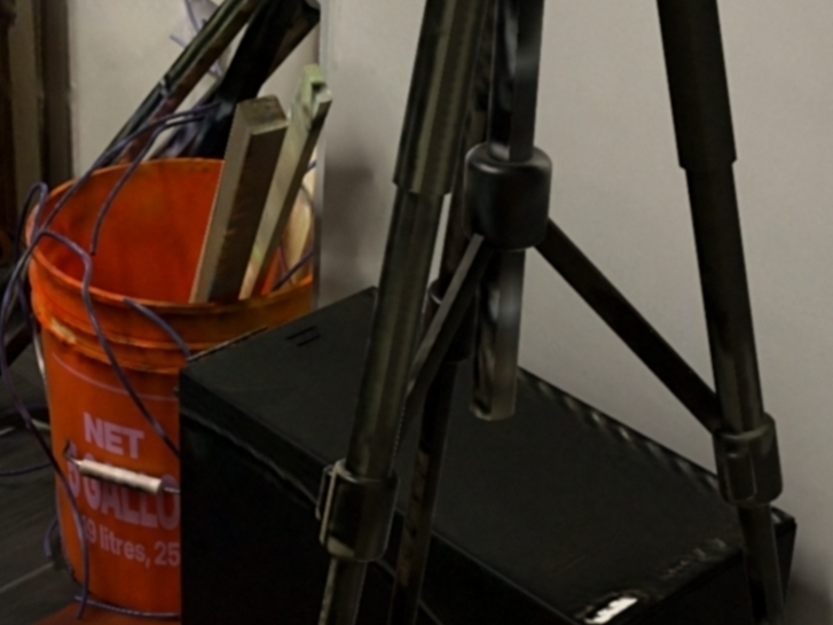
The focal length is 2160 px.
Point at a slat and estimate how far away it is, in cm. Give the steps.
Pixel: (254, 155)
Endpoints: (215, 194), (264, 206)
Span in the image = √((264 - 215)² + (206 - 194)²) = 50 px
Physical span ≈ 4.4 cm
Distance from the camera = focal length · physical span / span in the image = 2160 · 4.4 / 50 = 190.1 cm
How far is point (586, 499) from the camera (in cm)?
154.0
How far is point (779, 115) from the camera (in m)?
1.47
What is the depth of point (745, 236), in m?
1.52
